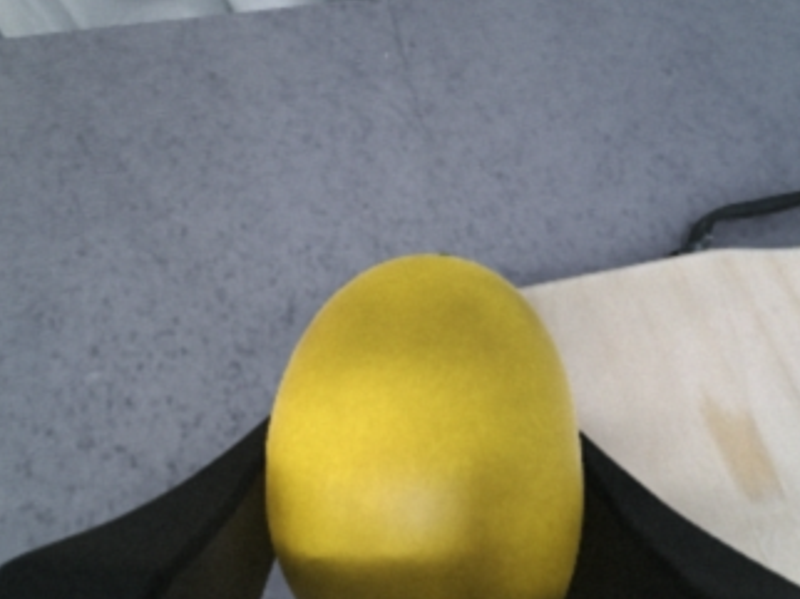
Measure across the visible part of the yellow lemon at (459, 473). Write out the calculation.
Physical span ≈ 5.4 cm
Edges: (266, 473), (580, 473)
Span in the image = 580 - 266 = 314 px
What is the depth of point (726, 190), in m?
0.232
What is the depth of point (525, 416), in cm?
8.0
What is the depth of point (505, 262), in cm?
21.5
